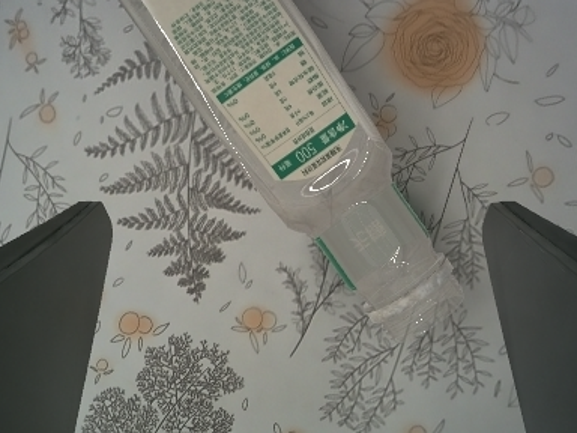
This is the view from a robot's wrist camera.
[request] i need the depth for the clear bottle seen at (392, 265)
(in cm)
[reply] approximately 27.4 centimetres
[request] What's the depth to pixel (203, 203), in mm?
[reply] approximately 327 millimetres
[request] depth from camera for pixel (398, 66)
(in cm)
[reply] approximately 31.8 centimetres
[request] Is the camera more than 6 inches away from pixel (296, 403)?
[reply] yes
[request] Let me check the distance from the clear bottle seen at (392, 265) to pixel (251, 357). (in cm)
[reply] approximately 9.2 centimetres
